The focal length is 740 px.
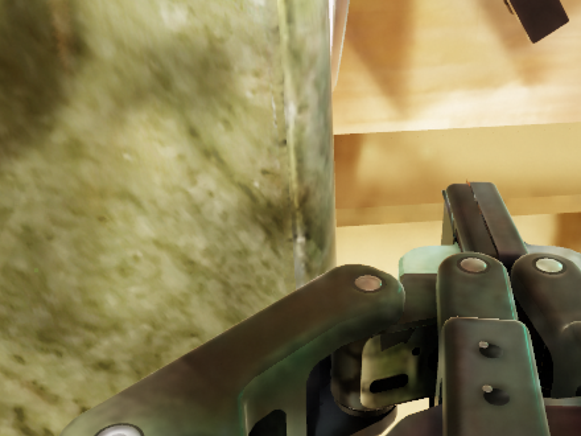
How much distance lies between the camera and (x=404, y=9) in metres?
1.198

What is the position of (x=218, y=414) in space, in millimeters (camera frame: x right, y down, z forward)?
(-9, 24, 93)

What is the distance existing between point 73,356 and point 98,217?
0.256ft

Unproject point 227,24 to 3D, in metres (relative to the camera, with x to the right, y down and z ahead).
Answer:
(-0.023, -0.072, 0.274)

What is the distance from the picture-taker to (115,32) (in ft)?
0.899

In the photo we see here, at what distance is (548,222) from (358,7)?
75.0 centimetres

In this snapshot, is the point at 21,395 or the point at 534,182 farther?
the point at 534,182

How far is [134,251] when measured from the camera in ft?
1.069

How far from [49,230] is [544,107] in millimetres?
1152

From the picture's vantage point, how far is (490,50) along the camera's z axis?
124.2cm

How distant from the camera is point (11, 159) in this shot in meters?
0.299

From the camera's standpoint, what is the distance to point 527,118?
51.72 inches

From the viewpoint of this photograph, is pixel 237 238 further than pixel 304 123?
Yes

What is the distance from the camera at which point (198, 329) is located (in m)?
0.351

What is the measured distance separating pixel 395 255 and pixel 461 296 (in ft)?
1.408

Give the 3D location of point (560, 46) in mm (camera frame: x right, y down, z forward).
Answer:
(468, -296, 1243)

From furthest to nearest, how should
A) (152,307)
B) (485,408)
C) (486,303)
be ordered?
(152,307), (486,303), (485,408)

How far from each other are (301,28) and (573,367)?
0.663 feet

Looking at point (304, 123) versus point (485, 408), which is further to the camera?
point (304, 123)

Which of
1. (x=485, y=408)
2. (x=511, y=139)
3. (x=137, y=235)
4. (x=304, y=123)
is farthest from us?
(x=511, y=139)

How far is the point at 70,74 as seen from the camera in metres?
0.282

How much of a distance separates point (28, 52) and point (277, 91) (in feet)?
0.305

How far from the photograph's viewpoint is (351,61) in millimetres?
1241
